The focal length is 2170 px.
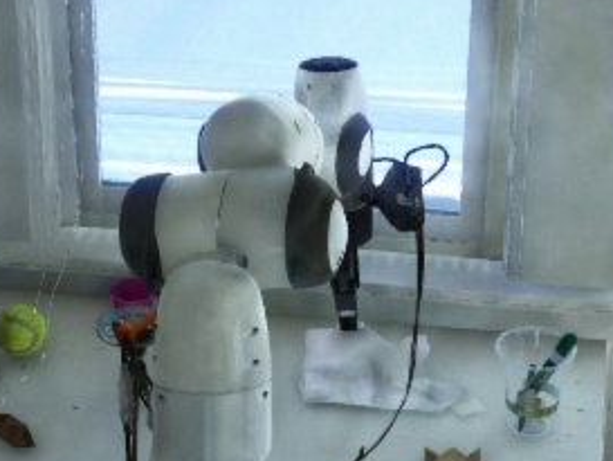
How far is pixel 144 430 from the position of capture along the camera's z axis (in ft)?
8.421

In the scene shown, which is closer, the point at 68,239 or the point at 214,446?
the point at 214,446

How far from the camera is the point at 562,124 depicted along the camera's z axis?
261.9 centimetres

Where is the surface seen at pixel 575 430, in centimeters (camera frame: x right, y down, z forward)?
(32.0, 23.8, 257.2)

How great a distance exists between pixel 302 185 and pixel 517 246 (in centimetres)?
72.9

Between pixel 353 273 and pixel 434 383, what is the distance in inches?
6.64

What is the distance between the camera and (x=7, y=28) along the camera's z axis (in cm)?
266.4

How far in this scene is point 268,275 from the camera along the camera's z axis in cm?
204.0

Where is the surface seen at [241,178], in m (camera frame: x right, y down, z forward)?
(-0.061, -0.049, 2.058)

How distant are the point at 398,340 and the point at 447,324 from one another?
0.239 ft

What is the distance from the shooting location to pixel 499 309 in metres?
2.752

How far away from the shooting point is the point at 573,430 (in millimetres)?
2572

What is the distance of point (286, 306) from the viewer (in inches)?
110.16

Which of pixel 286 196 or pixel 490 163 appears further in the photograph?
pixel 490 163

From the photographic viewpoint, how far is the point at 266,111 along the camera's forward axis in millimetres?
2105

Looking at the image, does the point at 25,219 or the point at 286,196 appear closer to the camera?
the point at 286,196

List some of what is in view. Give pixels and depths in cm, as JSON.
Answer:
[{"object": "window sill", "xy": [459, 275], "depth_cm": 274.4}, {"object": "white tissue", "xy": [342, 360], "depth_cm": 265.9}]

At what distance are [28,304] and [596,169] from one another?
0.753 meters
